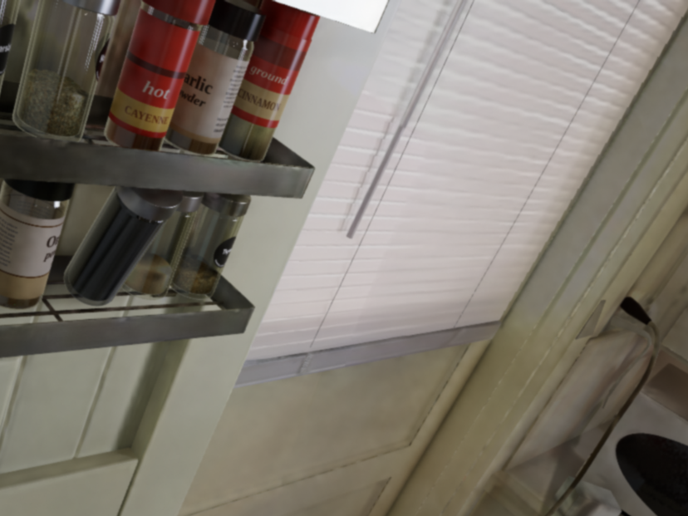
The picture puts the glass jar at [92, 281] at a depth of 532 millimeters.
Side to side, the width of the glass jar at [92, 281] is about 40 millimeters.
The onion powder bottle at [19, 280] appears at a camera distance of 496 millimeters.
